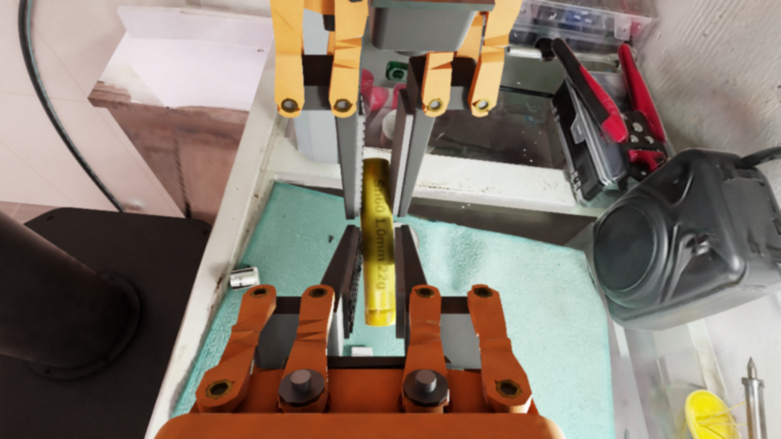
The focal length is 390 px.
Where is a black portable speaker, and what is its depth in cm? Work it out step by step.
Position in the image: (685, 235)
Endpoints: (685, 148), (690, 322)
Size in the image = √((690 - 685)² + (322 - 148)²) = 174 px
Actual size ≈ 13.2 cm
Distance = focal length × actual size / size in the image = 390 × 13.2 / 174 = 29.6 cm
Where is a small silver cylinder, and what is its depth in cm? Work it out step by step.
Position in the image: (250, 280)
Endpoints: (230, 281), (259, 276)
Size in the image = √((259 - 230)² + (281 - 276)²) = 29 px
Actual size ≈ 2.3 cm
Distance = focal length × actual size / size in the image = 390 × 2.3 / 29 = 30.9 cm
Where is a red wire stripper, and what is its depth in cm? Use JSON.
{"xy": [627, 150], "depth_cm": 35.5}
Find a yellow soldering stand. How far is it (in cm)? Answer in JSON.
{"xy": [708, 409], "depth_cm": 31.9}
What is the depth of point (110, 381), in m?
0.682
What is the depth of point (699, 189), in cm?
27.5
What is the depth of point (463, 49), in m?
0.163
